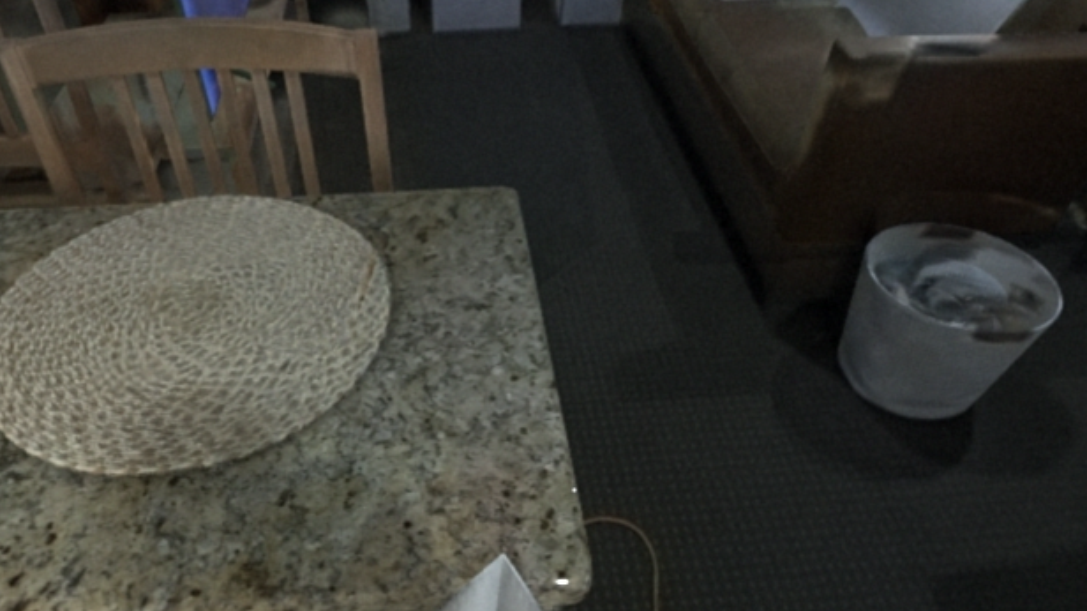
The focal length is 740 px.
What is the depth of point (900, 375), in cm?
177.2
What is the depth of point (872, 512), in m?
1.680
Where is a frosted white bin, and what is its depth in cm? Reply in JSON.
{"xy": [937, 331], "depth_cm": 163.1}
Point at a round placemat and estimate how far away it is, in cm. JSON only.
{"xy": [232, 329], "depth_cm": 69.5}
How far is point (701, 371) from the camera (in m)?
1.972
